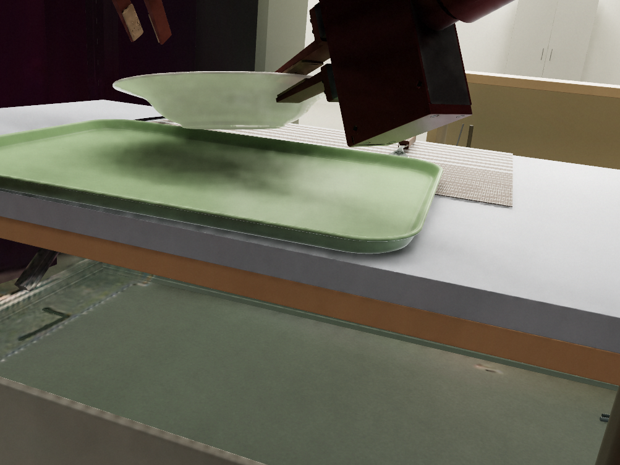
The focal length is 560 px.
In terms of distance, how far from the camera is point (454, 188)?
0.503 metres

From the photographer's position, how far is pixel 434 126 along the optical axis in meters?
0.365

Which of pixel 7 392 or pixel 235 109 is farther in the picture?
pixel 7 392

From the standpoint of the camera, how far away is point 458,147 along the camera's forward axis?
29.31 inches

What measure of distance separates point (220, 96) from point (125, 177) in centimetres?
9.9

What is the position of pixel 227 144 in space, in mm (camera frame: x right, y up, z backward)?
(-88, 94, -594)

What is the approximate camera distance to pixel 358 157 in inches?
22.09

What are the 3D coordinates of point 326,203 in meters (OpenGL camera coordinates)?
(0.012, 0.021, -0.409)

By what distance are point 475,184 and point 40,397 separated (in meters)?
0.507

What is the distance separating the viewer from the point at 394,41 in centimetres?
33.8

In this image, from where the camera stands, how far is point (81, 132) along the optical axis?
22.91 inches

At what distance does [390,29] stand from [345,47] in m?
0.040

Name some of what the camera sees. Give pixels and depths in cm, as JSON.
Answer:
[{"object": "white deep plate", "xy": [259, 107], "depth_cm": 46.7}, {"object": "green tray", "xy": [70, 166], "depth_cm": 45.1}]

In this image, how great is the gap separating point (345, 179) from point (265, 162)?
0.278ft

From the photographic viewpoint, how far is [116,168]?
45.6cm

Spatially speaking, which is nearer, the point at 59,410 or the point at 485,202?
the point at 485,202

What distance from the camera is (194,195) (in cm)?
40.1

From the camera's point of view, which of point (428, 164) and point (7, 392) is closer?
point (428, 164)
